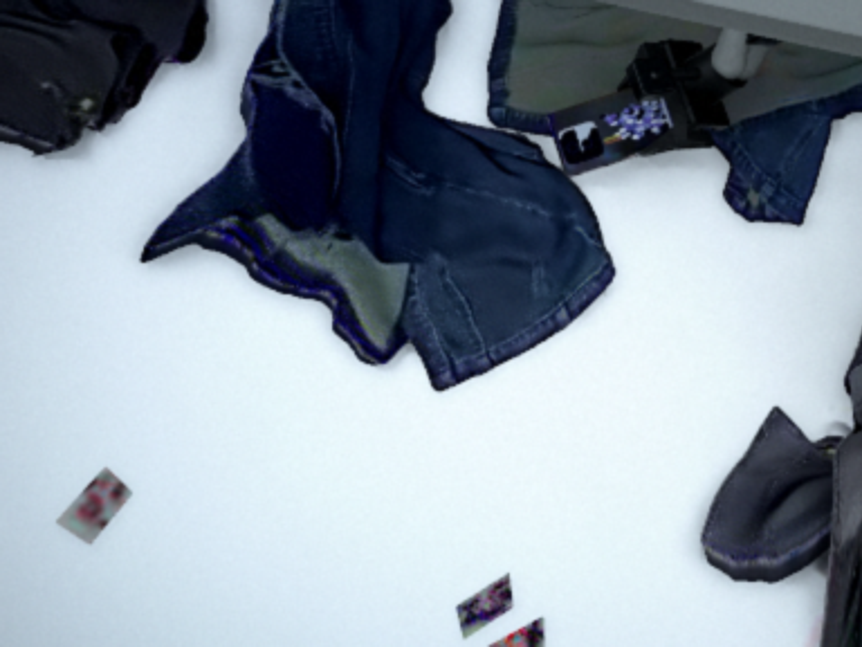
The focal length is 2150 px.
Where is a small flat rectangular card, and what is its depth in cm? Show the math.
Position in the image: (108, 490)
Opposite edges: (72, 534), (118, 480)
Span in the image = √((118 − 72)² + (534 − 480)²) = 71 px
Actual span ≈ 7.8 cm
Distance from the camera = focal length × actual span ÷ span in the image = 2150 × 7.8 ÷ 71 = 236.2 cm
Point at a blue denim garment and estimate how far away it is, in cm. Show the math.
Position in the image: (360, 207)
Opposite edges: (240, 106), (614, 276)
Span in the image = √((614 − 240)² + (276 − 106)²) = 411 px
Actual span ≈ 46.5 cm
Distance from the camera = focal length × actual span ÷ span in the image = 2150 × 46.5 ÷ 411 = 243.2 cm
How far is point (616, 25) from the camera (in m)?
2.479
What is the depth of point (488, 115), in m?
2.474
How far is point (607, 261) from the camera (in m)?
2.431
